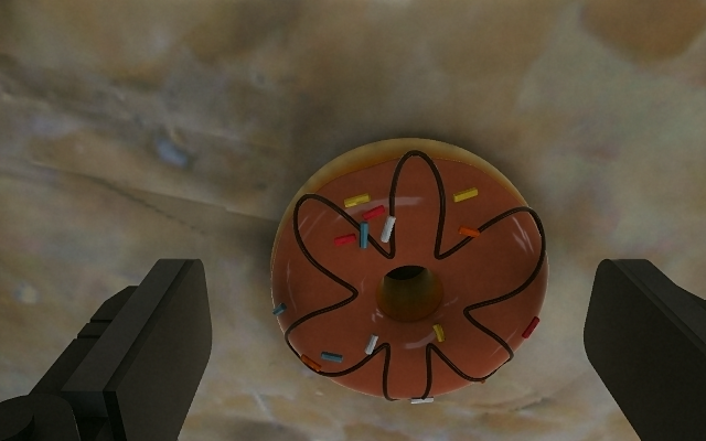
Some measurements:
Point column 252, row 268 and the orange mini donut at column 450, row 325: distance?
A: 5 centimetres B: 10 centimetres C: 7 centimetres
A

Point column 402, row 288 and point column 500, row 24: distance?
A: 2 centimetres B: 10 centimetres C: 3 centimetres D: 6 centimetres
D

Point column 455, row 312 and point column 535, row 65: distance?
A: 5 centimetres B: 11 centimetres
A

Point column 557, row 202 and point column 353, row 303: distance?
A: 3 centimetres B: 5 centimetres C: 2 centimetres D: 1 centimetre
B

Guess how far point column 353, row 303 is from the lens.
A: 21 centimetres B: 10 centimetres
B

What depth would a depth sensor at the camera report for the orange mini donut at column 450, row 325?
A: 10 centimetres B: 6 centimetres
A

